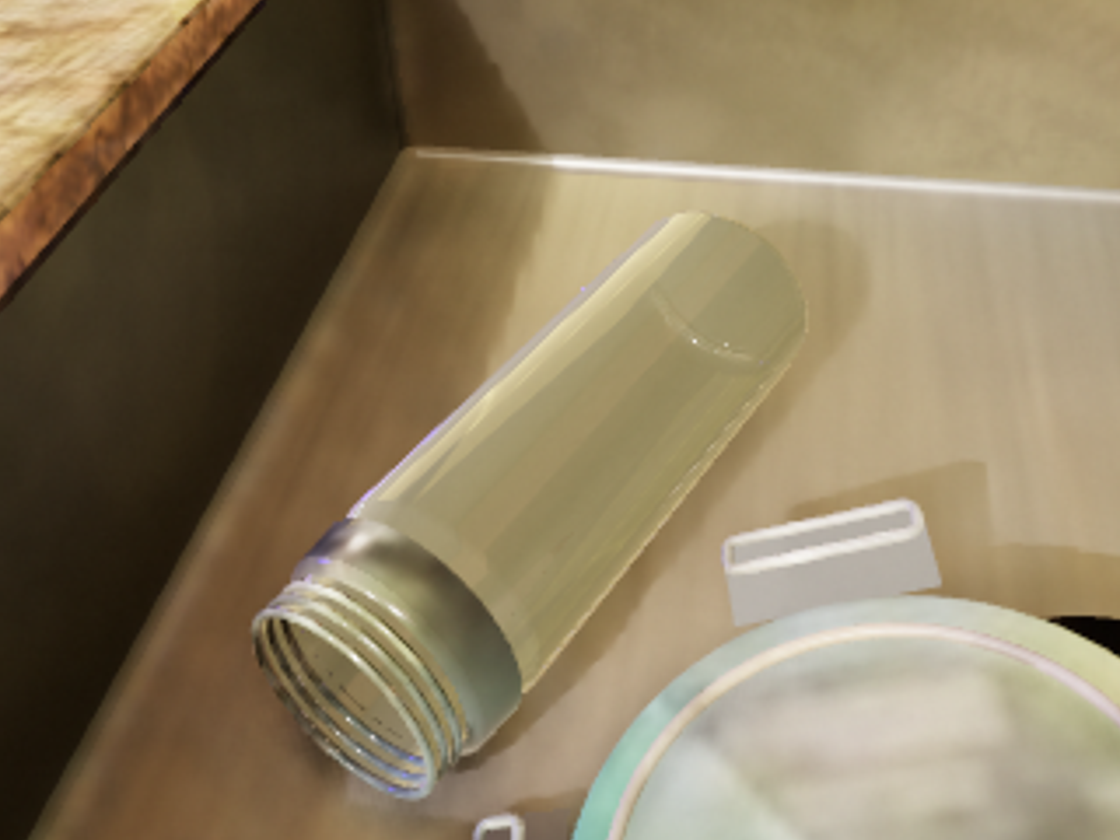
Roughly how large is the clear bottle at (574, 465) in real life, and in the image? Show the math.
Real span ≈ 20.7 cm
Opposite edges: (308, 732), (783, 257)
Span in the image = sqrt((783 - 308)^2 + (732 - 257)^2) = 672 px
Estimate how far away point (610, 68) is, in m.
0.542
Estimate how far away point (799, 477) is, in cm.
41.4
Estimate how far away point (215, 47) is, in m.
0.395
